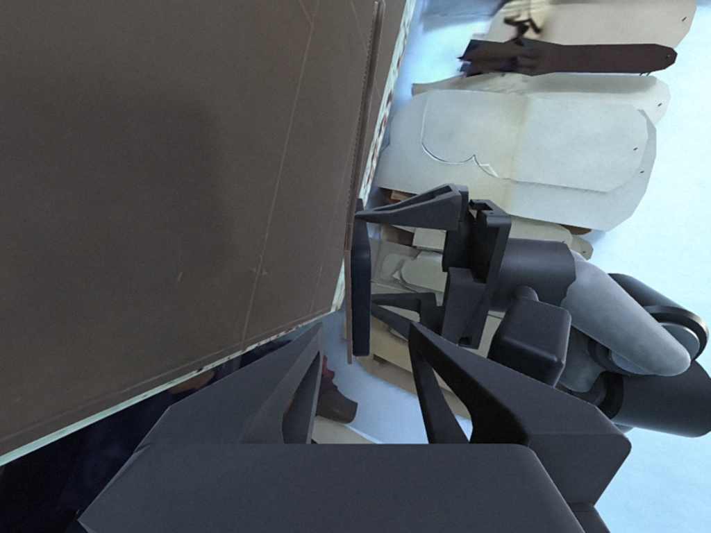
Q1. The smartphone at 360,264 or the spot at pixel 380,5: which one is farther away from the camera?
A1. smartphone at 360,264

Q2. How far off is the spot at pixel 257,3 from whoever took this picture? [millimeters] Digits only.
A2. 297

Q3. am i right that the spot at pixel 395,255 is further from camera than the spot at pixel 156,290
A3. yep

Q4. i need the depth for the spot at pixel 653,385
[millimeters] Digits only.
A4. 164

